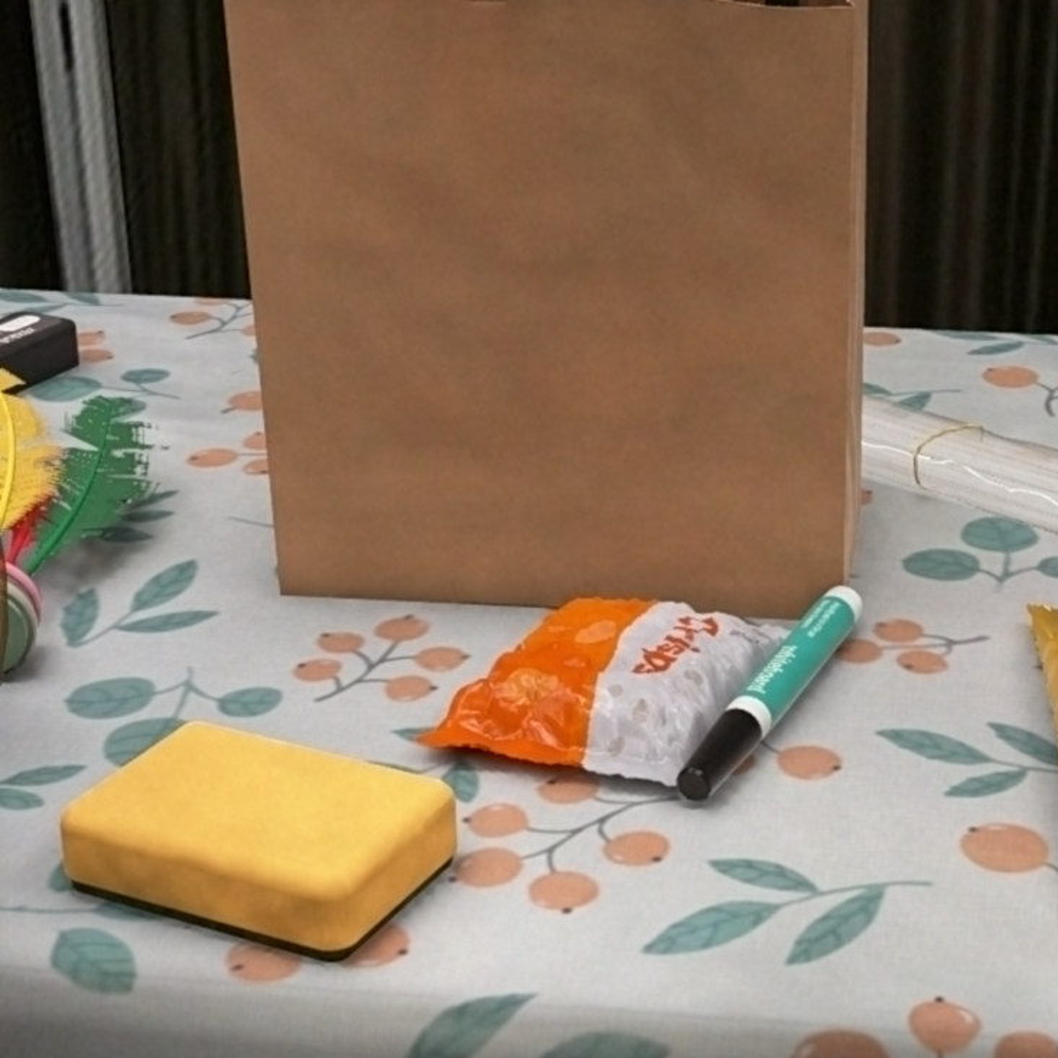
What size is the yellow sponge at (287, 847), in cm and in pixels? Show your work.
Physical size ~ 10.5 cm
Endpoints: (79, 796), (431, 883)
Size in the image = sqrt((431 - 79)**2 + (883 - 796)**2) = 363 px
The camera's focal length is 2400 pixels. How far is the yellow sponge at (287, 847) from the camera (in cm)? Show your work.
Distance from the camera = focal length * physical size / size in the image = 2400 * 10.5 / 363 = 69.4 cm
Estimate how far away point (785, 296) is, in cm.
84.0
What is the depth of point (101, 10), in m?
1.312
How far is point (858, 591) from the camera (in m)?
0.906
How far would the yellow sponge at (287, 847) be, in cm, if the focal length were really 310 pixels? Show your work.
Distance from the camera = focal length * physical size / size in the image = 310 * 10.5 / 363 = 9.0 cm
